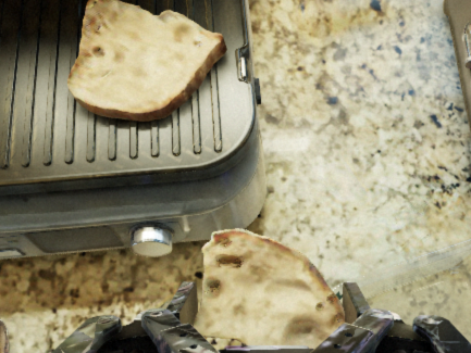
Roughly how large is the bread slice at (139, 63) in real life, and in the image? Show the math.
Actual size: about 8.6 cm
Edges: (79, 48), (203, 80)
Apparent size = sqrt((203 - 79)^2 + (80 - 48)^2) = 128 px
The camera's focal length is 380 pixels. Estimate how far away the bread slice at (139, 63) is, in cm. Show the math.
Distance = focal length * actual size / apparent size = 380 * 8.6 / 128 = 25.5 cm
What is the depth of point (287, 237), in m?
0.34
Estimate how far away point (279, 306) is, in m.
0.19
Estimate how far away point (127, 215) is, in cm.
26.8
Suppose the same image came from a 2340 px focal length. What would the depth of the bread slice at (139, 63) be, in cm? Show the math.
Distance = focal length * actual size / apparent size = 2340 * 8.6 / 128 = 157.2 cm
